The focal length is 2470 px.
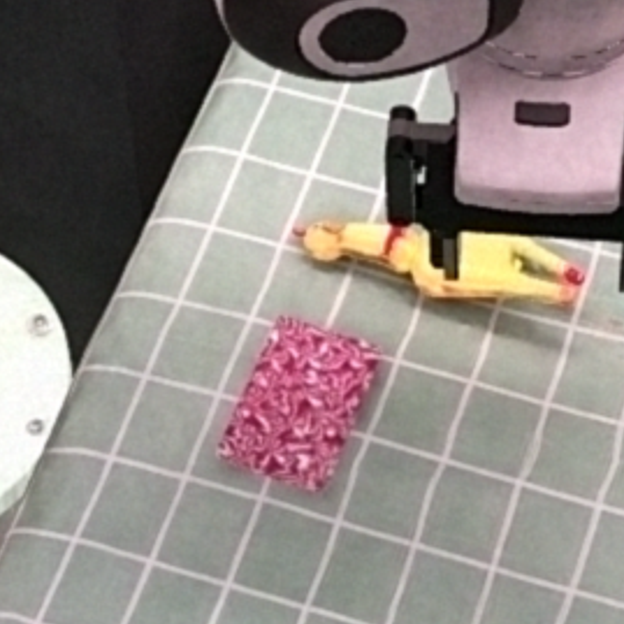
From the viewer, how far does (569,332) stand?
1231mm

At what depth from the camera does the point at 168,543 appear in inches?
46.01

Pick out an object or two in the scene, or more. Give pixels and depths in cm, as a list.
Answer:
- pink patterned rectangle (272,423): 119.9 cm

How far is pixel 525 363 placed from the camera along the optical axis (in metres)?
1.222

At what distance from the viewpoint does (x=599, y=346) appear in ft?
4.023

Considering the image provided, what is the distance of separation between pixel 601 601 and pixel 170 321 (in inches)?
10.14

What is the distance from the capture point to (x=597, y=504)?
1.179 m

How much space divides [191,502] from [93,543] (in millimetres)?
50

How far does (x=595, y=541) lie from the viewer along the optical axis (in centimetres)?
116.9

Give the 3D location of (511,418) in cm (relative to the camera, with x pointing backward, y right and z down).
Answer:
(-120.4, 9.7, 5.2)

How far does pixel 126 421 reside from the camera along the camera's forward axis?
3.959 feet

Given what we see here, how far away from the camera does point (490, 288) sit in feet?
3.972

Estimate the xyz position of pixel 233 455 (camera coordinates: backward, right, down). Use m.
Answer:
(-1.189, -0.038, 0.069)
